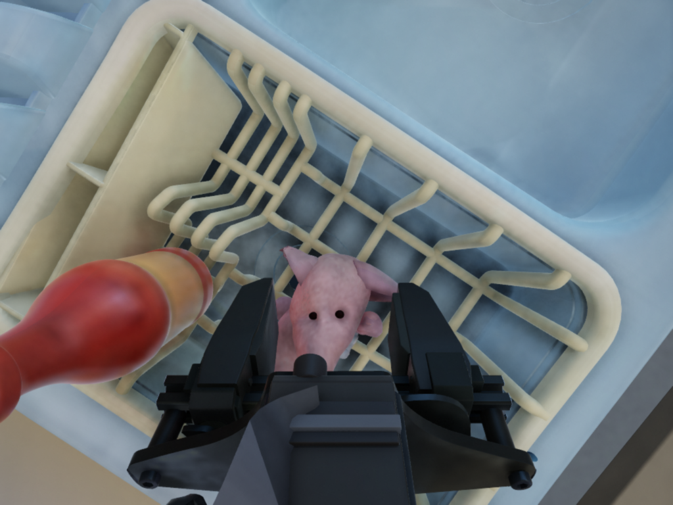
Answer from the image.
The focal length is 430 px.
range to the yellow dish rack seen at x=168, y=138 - 15.3 centimeters
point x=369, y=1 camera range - 19.3 centimeters
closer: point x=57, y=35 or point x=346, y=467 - point x=346, y=467
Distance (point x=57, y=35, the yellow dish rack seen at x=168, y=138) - 4.2 centimeters
